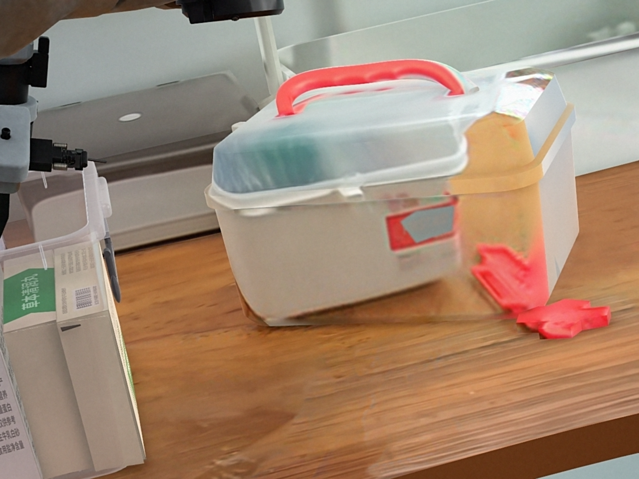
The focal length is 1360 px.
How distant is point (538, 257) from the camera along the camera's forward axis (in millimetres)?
918

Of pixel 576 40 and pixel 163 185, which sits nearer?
pixel 163 185

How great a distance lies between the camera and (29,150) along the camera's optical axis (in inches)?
31.86

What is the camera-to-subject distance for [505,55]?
1419 millimetres

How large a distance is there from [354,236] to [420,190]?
6.3cm

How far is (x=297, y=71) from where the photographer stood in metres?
1.369

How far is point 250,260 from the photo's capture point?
3.214 ft

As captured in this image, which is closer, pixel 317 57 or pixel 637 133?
pixel 637 133

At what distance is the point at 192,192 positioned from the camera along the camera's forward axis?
4.044 feet

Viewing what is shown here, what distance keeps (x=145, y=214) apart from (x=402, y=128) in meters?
0.380

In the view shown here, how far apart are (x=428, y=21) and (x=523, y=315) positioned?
55.5 cm

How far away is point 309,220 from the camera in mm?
951

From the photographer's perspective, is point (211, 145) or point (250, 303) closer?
point (250, 303)

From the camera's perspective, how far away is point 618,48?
1152mm

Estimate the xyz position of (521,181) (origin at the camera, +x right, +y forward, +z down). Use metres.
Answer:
(0.132, 0.889, -0.038)

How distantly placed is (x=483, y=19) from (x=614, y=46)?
279 mm

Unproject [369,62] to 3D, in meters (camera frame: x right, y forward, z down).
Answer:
(0.051, 1.390, -0.182)

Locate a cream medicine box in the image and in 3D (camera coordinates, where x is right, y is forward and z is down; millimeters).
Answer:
(126,425), at (-116, 812, 111)
